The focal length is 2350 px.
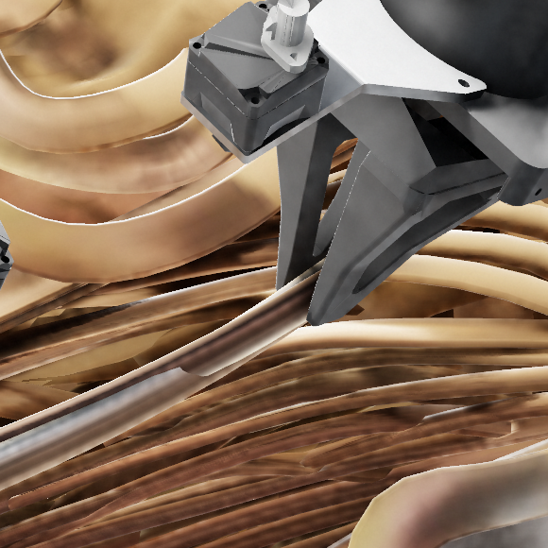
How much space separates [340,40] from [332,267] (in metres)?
0.086

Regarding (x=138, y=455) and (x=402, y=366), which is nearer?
(x=138, y=455)

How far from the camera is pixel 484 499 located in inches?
29.89

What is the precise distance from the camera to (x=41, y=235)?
714 millimetres

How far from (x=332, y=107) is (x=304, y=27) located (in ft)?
0.102

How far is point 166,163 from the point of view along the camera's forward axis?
0.770m

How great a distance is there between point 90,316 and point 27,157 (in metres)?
0.059

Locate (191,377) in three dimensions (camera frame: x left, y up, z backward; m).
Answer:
(0.023, -0.029, -0.666)

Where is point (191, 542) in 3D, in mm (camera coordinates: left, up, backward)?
(27, -88, -766)

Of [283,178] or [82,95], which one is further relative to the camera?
[82,95]

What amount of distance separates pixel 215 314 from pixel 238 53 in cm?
21.2

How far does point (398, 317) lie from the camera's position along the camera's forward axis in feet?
2.601

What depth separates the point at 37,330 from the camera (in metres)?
0.734

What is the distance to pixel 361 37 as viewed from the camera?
599 mm

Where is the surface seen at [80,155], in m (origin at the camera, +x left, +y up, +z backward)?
(0.063, 0.038, -0.762)

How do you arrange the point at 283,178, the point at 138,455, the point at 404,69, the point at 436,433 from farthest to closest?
the point at 436,433, the point at 138,455, the point at 283,178, the point at 404,69

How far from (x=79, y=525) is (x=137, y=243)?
3.59 inches

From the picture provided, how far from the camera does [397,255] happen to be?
675 millimetres

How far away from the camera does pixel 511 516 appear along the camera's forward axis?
0.760 m

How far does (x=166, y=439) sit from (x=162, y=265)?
5.8cm

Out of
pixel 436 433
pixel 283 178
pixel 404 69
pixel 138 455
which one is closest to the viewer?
pixel 404 69

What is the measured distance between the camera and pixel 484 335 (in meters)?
0.770

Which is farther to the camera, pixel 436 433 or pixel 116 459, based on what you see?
pixel 436 433
